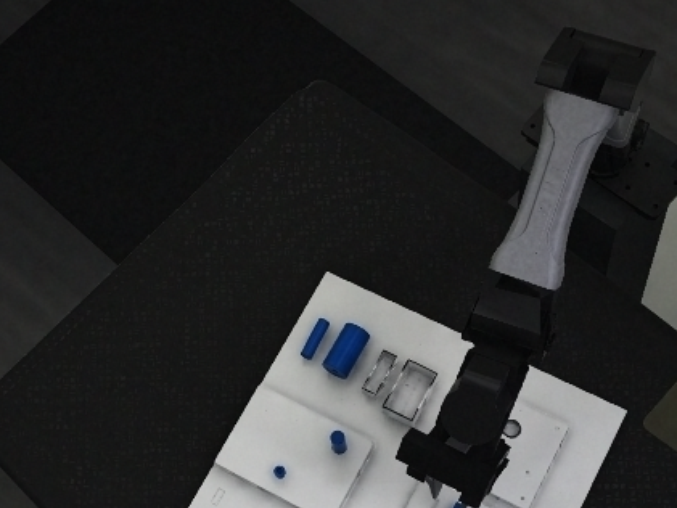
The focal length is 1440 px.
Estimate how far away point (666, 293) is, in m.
2.224
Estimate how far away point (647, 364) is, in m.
1.643
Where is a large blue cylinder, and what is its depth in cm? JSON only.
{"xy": [346, 352], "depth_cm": 165.6}
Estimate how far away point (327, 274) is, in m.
1.738
